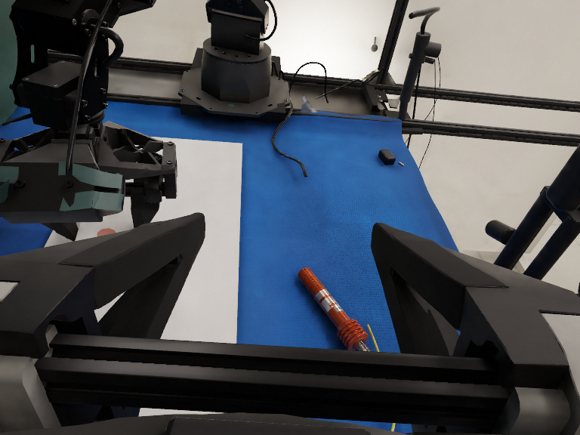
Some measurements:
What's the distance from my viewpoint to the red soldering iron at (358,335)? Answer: 42.7 centimetres
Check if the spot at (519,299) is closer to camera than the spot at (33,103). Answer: yes
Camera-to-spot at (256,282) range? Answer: 49.7 centimetres
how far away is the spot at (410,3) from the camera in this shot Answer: 102.8 centimetres
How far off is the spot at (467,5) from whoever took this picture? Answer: 103.9 centimetres
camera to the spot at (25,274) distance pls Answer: 9.0 centimetres
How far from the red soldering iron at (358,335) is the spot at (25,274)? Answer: 37.6 centimetres
